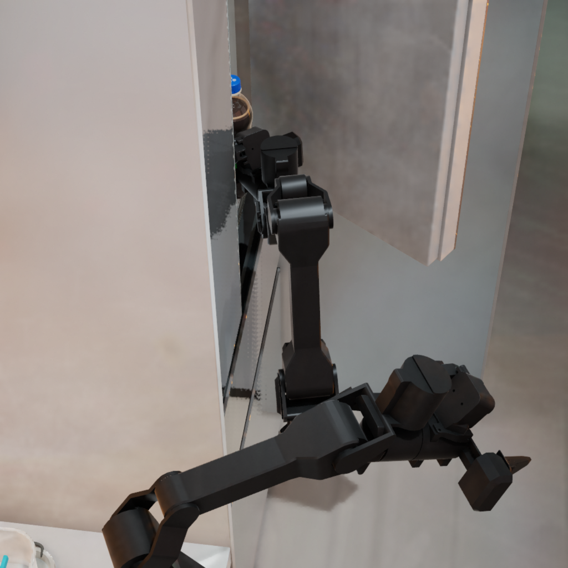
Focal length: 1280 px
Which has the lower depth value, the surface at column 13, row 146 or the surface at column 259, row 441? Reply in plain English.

From the camera's viewpoint, the closer of the surface at column 13, row 146 and the surface at column 259, row 441 is the surface at column 13, row 146.

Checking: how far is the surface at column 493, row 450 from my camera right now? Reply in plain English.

The surface at column 493, row 450 is at a depth of 9.5 feet.

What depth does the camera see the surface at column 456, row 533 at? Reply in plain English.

In this image, the depth of the surface at column 456, row 533 is roughly 9.0 feet.

